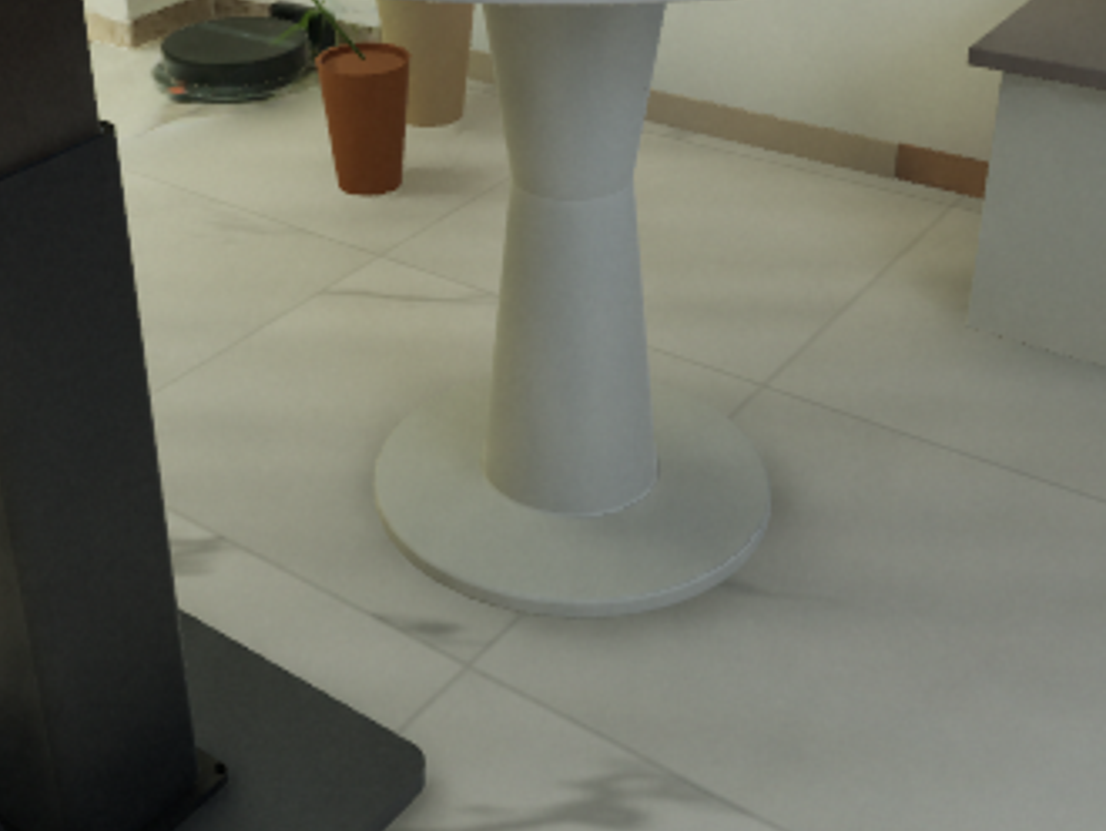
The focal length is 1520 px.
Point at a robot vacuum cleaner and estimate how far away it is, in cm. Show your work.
Position in the image: (276, 55)
Opposite edges: (160, 56), (307, 56)
Size in pixels = 307 - 160 = 147 px
Physical size ≈ 31.6 cm
Depth = focal length · physical size / size in pixels = 1520 · 31.6 / 147 = 326.7 cm
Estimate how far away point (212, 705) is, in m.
1.597
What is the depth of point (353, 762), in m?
1.516
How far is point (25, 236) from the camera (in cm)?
114.4
